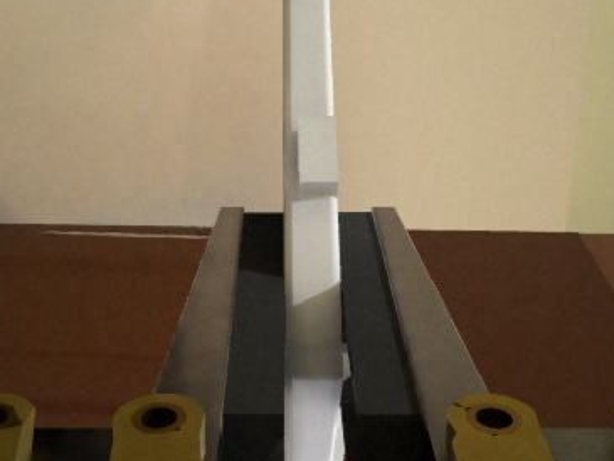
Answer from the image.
larger camera distance the spot at pixel (463, 456) or the spot at pixel (155, 364):
spot at pixel (155, 364)
depth separation the spot at pixel (344, 270) to the spot at pixel (434, 263) (m):
1.249
measured depth of the spot at pixel (547, 271) (m):
1.378
viewer distance to the spot at pixel (296, 74) (m):
0.170
